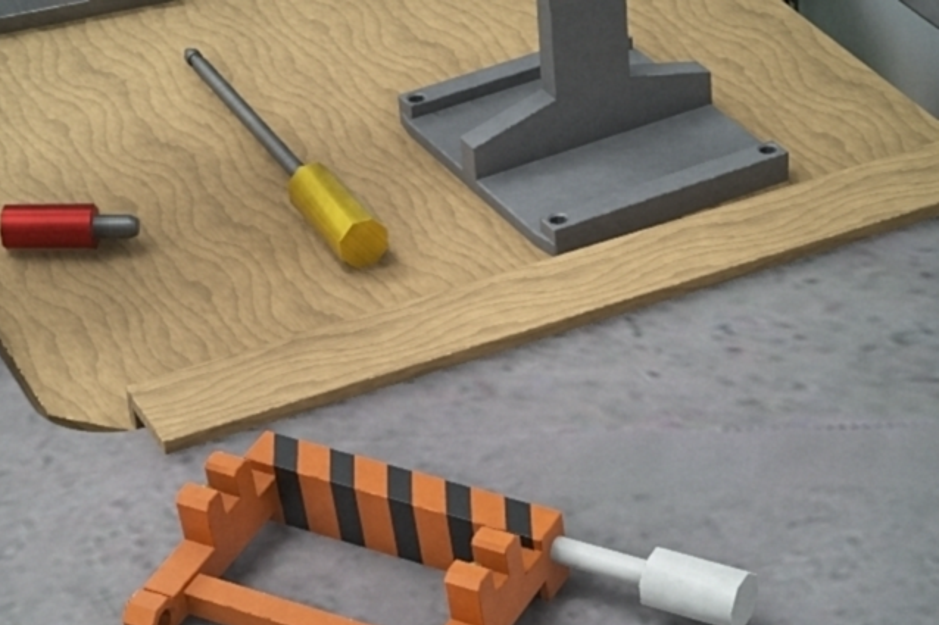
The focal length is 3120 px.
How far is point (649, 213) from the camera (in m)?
0.98
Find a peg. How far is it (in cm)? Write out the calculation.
Pixel: (56, 218)
Opposite edges: (0, 226), (139, 226)
Size in pixels = 139 - 0 = 139 px
Physical size: about 4.5 cm
Distance = focal length * physical size / size in pixels = 3120 * 4.5 / 139 = 101.0 cm
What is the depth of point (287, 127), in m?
1.06
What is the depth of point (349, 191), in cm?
99.1
